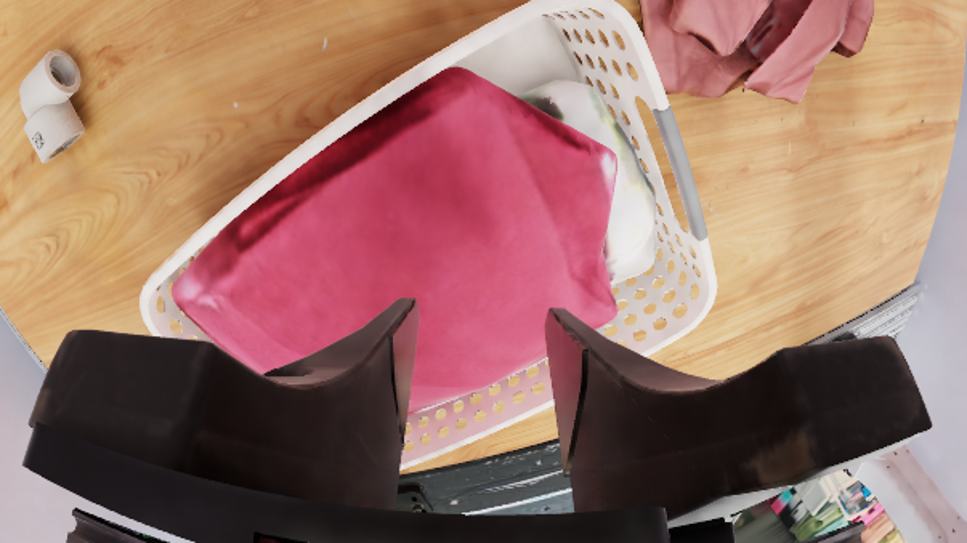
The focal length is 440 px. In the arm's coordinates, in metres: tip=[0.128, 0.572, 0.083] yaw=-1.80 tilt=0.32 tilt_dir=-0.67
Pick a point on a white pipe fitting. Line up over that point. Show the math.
White pipe fitting: at (53, 132)
Where the gripper would land: (466, 237)
Offset right in the image ≈ -0.246 m
Offset up in the image ≈ 0.063 m
Image right, in the arm's axes = (cos(yaw), sin(yaw)) = (cos(-1.80), sin(-1.80)) = (-0.227, -0.974)
Image up, in the arm's axes = (-sin(yaw), cos(yaw)) = (0.974, -0.227)
Move = offset right × image right + offset up × image up = -0.246 × (-0.227, -0.974) + 0.063 × (0.974, -0.227) = (0.117, 0.225) m
Target = tip + move = (0.128, 0.572) + (0.117, 0.225) = (0.245, 0.797) m
Distance to move = √(0.117² + 0.225²) = 0.254 m
Lined up before the move (within 0.02 m)? 0.254 ≥ 0.02, so no
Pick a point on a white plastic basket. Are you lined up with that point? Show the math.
White plastic basket: at (512, 56)
Where the gripper would land: (466, 237)
Offset right in the image ≈ 0.038 m
Offset up in the image ≈ 0.061 m
Image right, in the arm's axes = (cos(yaw), sin(yaw)) = (cos(-1.80), sin(-1.80)) = (-0.227, -0.974)
Image up, in the arm's axes = (-sin(yaw), cos(yaw)) = (0.974, -0.227)
Move = offset right × image right + offset up × image up = 0.038 × (-0.227, -0.974) + 0.061 × (0.974, -0.227) = (0.051, -0.051) m
Target = tip + move = (0.128, 0.572) + (0.051, -0.051) = (0.179, 0.521) m
Distance to move = √(0.051² + (-0.051)²) = 0.072 m
Lined up (within 0.02 m)? 0.072 ≥ 0.02, so no
